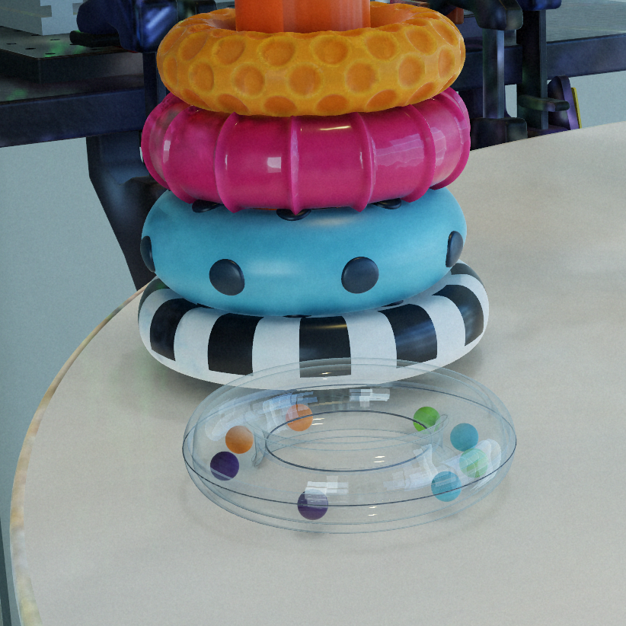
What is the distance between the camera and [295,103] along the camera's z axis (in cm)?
47.8

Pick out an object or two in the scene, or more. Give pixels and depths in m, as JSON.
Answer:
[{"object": "clear ring", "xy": [254, 454], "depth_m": 0.415}, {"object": "orange ring", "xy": [403, 76], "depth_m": 0.484}, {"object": "blue polka dot ring", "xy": [258, 270], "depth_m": 0.487}]

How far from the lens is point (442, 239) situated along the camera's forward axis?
19.89 inches

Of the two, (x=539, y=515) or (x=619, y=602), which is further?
(x=539, y=515)

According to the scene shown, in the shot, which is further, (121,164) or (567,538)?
(121,164)

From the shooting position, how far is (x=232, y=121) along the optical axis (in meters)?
0.489

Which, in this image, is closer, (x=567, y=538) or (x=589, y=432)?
(x=567, y=538)

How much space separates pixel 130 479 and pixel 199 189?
3.51 inches

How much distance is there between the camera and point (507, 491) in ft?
1.441

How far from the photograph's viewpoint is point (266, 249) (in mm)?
487

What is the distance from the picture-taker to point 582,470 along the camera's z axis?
451 mm

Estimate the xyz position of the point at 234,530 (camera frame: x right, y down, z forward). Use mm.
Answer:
(-19, 52, 422)

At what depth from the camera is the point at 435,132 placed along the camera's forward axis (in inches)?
19.58

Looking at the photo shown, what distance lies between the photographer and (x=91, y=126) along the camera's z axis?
87.4cm

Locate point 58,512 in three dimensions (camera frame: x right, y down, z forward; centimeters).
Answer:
(-6.3, 4.9, 43.6)

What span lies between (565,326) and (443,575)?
0.187 metres

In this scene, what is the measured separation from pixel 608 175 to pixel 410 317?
0.962 feet

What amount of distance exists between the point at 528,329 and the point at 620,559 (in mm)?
173
